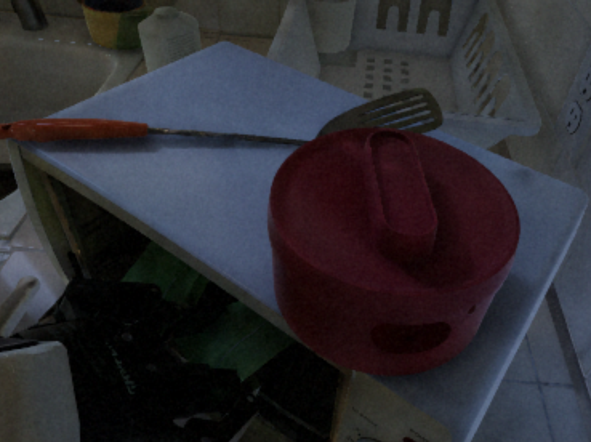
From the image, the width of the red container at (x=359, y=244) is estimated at 0.110 m.
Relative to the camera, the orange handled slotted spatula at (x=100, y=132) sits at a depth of 0.336 m.
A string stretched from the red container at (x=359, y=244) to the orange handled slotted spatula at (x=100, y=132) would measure 0.223 m.
